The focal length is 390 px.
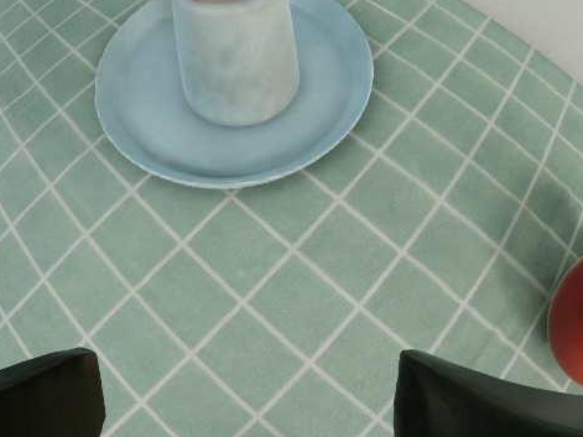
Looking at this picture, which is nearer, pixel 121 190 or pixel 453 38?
pixel 121 190

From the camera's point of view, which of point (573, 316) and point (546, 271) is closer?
point (573, 316)

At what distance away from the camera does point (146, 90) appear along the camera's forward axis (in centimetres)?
23.4

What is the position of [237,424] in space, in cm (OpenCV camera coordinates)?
(-2.6, 10.5, 17.7)

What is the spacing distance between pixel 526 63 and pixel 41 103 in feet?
1.258

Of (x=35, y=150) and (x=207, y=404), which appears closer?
(x=207, y=404)

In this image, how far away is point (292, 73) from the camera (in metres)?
0.213

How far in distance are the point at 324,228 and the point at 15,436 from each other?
0.182 metres

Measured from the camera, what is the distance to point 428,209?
0.215 m

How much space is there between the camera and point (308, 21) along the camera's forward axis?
25.6 cm

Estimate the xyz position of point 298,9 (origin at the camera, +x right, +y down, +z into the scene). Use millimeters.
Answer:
(8, -155, 259)

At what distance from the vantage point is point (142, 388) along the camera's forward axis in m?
0.180

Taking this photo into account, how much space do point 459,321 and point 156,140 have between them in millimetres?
205

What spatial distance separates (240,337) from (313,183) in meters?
0.094

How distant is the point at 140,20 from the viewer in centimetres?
24.3

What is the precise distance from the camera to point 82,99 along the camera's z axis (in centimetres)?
23.8

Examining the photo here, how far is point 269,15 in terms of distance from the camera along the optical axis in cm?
16.3
